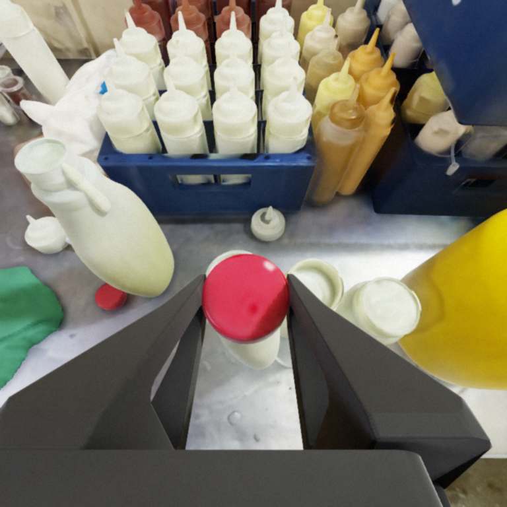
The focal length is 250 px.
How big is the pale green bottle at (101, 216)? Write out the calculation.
Real size ≈ 20.7 cm
Edges: (44, 137), (158, 295)
Apparent size = √((158 − 44)² + (295 − 137)²) = 195 px
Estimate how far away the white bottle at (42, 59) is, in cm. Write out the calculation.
Real size ≈ 6.0 cm
Edges: (25, 73), (52, 52)
Apparent size = √((52 − 25)² + (73 − 52)²) = 34 px
Depth = focal length × real size / apparent size = 250 × 6.0 / 34 = 44.1 cm
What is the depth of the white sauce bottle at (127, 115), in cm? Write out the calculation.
Real size ≈ 5.5 cm
Edges: (105, 128), (145, 106)
Apparent size = √((145 − 105)² + (128 − 106)²) = 46 px
Depth = focal length × real size / apparent size = 250 × 5.5 / 46 = 29.9 cm
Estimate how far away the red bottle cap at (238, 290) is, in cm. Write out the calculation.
Real size ≈ 3.8 cm
Edges: (214, 266), (277, 330)
Apparent size = √((277 − 214)² + (330 − 266)²) = 90 px
Depth = focal length × real size / apparent size = 250 × 3.8 / 90 = 10.6 cm
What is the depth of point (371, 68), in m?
0.355
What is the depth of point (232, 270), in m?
0.107
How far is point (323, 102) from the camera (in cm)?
33.8
